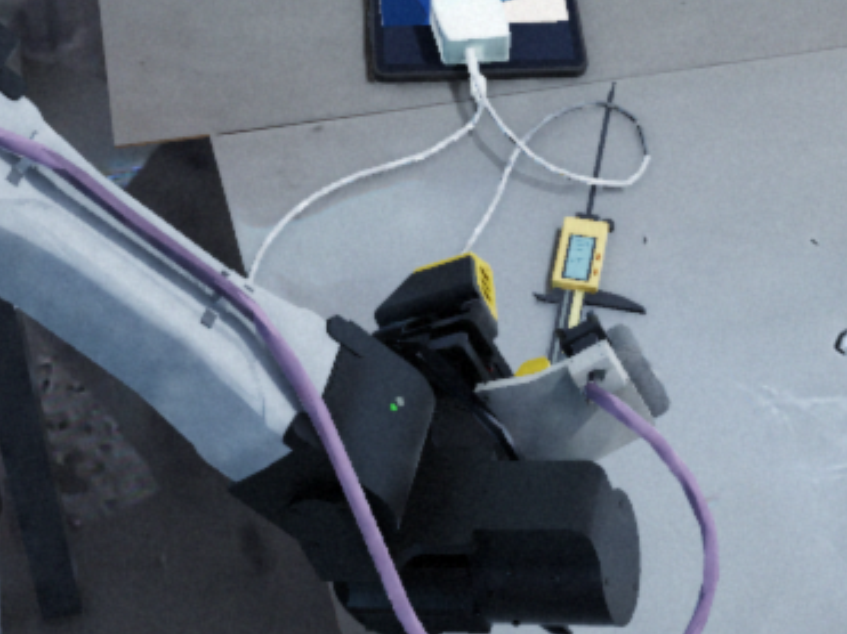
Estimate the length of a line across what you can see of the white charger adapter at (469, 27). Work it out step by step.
Actual size ≈ 5.9 cm
Edge pixels: (432, 27), (509, 27)
Apparent size = 509 − 432 = 77 px
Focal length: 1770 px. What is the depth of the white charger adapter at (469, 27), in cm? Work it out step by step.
Depth = focal length × actual size ÷ apparent size = 1770 × 5.9 ÷ 77 = 135.6 cm
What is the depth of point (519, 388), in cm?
82.0
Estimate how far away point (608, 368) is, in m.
0.793
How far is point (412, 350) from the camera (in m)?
0.771
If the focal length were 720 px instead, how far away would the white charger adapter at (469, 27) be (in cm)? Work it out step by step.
Depth = focal length × actual size ÷ apparent size = 720 × 5.9 ÷ 77 = 55.2 cm
